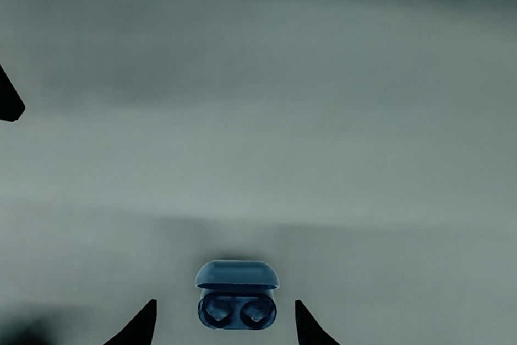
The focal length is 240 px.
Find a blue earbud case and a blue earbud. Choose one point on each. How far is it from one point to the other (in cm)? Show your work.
Blue earbud case: pixel (237, 293), depth ~ 13.8 cm
Blue earbud: pixel (224, 308), depth ~ 13.6 cm
Difference across the image ~ 1.0 cm
Depth difference = 13.8 - 13.6 = 0.2 cm
Distance = sqrt(difference across the image**2 + depth difference**2) = sqrt(1.0**2 + 0.2**2) = 1.0 cm
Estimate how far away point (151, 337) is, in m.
0.130
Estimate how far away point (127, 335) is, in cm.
10.8
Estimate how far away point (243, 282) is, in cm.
12.2
